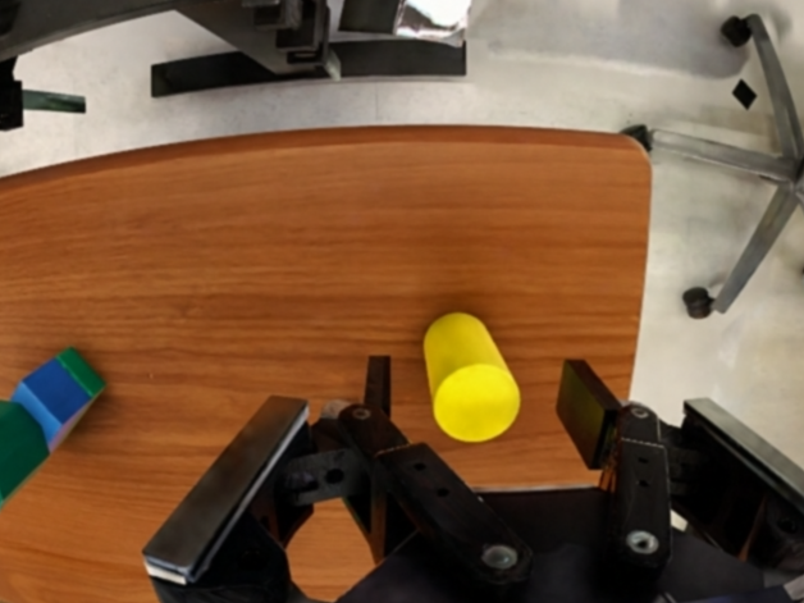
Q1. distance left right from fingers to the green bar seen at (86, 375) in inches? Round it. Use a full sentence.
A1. The lateral move that lines the hand up with the green bar seen at (86, 375) is 7 in left.

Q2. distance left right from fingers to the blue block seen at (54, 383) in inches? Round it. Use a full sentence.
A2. The lateral move that lines the hand up with the blue block seen at (54, 383) is 8 in left.

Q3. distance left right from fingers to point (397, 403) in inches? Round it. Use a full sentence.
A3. The lateral move that lines the hand up with point (397, 403) is 1 in left.

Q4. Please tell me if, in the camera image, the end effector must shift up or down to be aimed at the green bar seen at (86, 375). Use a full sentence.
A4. From the wrist cam's viewpoint, getting the tool on the green bar seen at (86, 375) means going down.

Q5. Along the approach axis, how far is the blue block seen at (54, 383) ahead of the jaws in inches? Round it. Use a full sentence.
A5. The axial distance from the jaws to the blue block seen at (54, 383) is 1 in.

